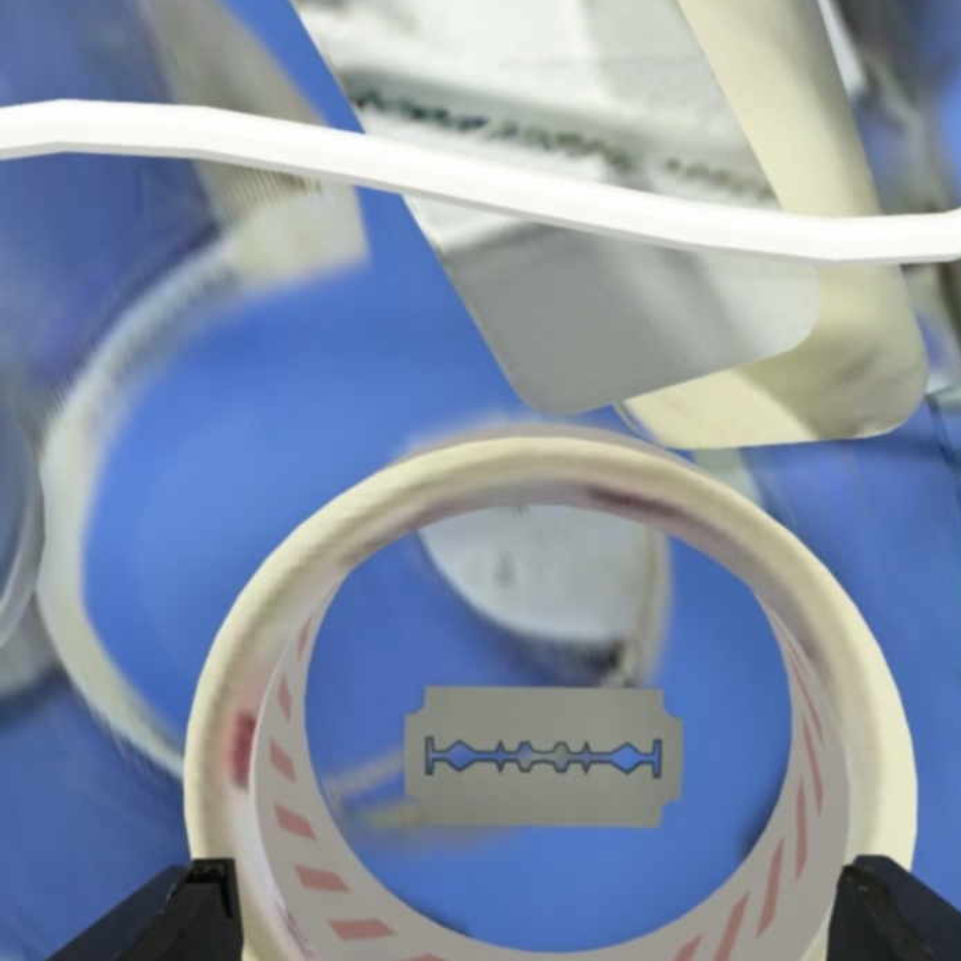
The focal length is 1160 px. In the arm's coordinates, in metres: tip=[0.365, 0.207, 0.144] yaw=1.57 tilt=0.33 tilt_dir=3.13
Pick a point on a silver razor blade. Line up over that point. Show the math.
Silver razor blade: pixel (492, 706)
Where the gripper would land: (537, 661)
Offset right in the picture ≈ -0.007 m
Offset up in the picture ≈ -0.006 m
Picture right, in the arm's axes = (cos(yaw), sin(yaw)) = (cos(1.57), sin(1.57)) = (0.001, 1.000)
Picture up, in the arm's axes = (-sin(yaw), cos(yaw)) = (-1.000, 0.001)
Move = offset right · picture right + offset up · picture up = -0.007 · (0.001, 1.000) + (-0.006) · (-1.000, 0.001) = (0.006, -0.007) m
Target = tip + move = (0.365, 0.207) + (0.006, -0.007) = (0.371, 0.200) m
Distance to move = √(0.006² + (-0.007)²) = 0.009 m
Lined up to begin with (within 0.02 m)? 0.009 < 0.02, so yes
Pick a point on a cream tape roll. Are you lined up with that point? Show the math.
Cream tape roll: pixel (816, 820)
Where the gripper would land: (537, 661)
Offset right in the picture ≈ 0.037 m
Offset up in the picture ≈ -0.016 m
Picture right, in the arm's axes = (cos(yaw), sin(yaw)) = (cos(1.57), sin(1.57)) = (0.001, 1.000)
Picture up, in the arm's axes = (-sin(yaw), cos(yaw)) = (-1.000, 0.001)
Move = offset right · picture right + offset up · picture up = 0.037 · (0.001, 1.000) + (-0.016) · (-1.000, 0.001) = (0.016, 0.037) m
Target = tip + move = (0.365, 0.207) + (0.016, 0.037) = (0.381, 0.244) m
Distance to move = √(0.016² + 0.037²) = 0.040 m
Lined up (within 0.02 m)? 0.040 ≥ 0.02, so no
